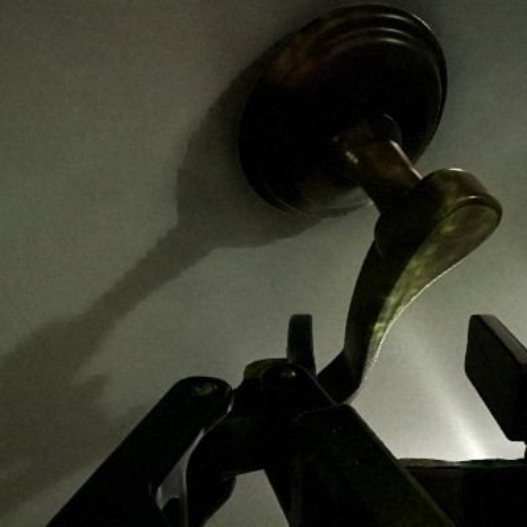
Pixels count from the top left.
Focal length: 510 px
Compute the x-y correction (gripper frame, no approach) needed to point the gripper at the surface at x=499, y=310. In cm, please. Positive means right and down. [8.9, 4.2]
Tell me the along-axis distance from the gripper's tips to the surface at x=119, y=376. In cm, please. 3.4
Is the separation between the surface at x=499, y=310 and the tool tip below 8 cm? no
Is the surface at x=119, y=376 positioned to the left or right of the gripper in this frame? left
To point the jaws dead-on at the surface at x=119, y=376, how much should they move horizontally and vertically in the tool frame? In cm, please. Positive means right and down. [-10.5, 3.4]
